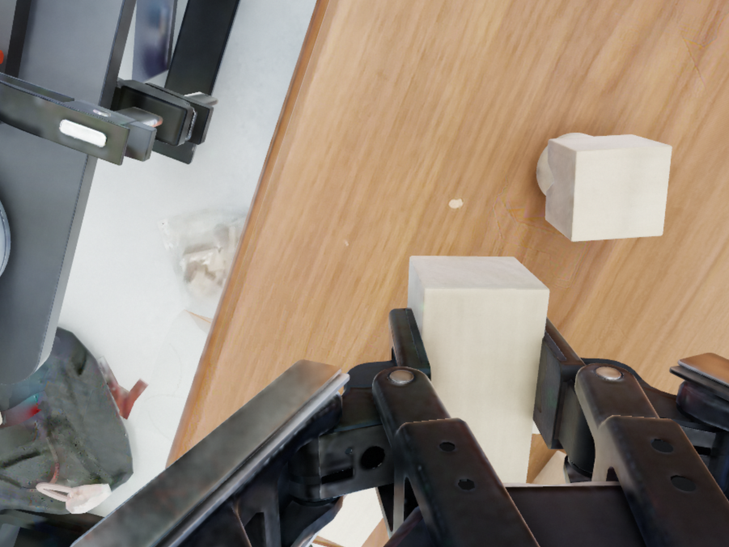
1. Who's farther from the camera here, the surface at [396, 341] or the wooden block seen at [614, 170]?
wooden block seen at [614, 170]
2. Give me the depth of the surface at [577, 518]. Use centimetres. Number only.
8.8
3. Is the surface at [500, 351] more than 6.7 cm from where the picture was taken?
yes
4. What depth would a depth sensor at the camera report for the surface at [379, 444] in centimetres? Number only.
11.9
